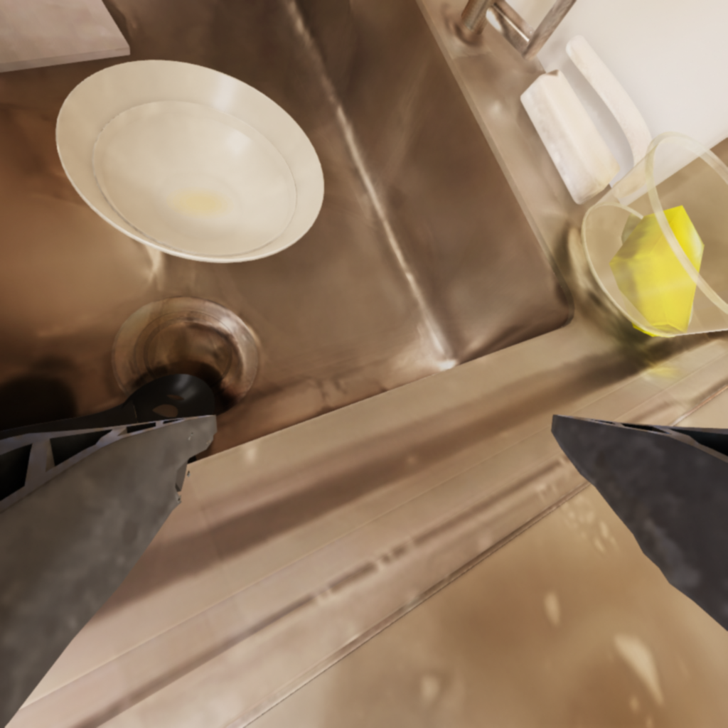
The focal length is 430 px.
Q1. please estimate depth for the white scrub brush at (589,166)
Options: 0.170 meters | 0.342 meters | 0.688 meters | 1.383 meters
A1. 0.342 meters

Q2. Compared with the point at (208,680), is the white dish at (286,171) farther from the camera?
Options: Yes | No
A2. Yes

Q3. Need depth of the metal tap handle at (540,31) from the camera.
Options: 0.355 meters | 0.234 meters
A3. 0.355 meters

Q4. What's the camera-distance offset of the point at (423,238) beyond the point at (158,356)?
Options: 0.102 meters | 0.163 meters
A4. 0.102 meters

Q5. i need the depth for the point at (281,38)
Options: 0.924 meters | 0.528 meters | 1.615 meters
A5. 0.528 meters

Q6. What's the as-the-crow-flies distance from the white scrub brush at (589,166) to the point at (423,238)?
Options: 0.155 meters | 0.254 meters
A6. 0.155 meters

Q7. In this image, which is closer: the point at (514,455) or the point at (587,3)?
Options: the point at (514,455) | the point at (587,3)
A7. the point at (514,455)

